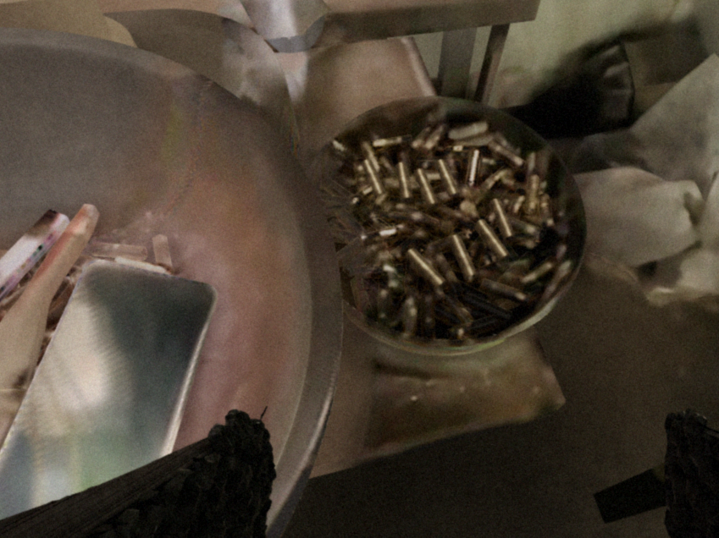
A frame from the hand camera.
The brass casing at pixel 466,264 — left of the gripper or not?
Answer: No.
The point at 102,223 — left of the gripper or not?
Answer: Yes.
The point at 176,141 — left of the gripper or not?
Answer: Yes.
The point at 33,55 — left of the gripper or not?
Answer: Yes.
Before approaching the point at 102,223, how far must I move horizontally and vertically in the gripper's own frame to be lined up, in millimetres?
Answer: Left by 208 millimetres, down by 20 millimetres.
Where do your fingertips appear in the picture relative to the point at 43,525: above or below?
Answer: Above.
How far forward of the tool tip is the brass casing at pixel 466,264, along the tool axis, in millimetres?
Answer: ~252 millimetres.
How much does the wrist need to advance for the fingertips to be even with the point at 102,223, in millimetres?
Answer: ~263 millimetres.
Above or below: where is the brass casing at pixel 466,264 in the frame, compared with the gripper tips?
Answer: Above.
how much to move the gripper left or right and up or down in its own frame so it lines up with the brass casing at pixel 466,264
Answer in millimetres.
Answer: Right by 26 millimetres, down by 44 millimetres.
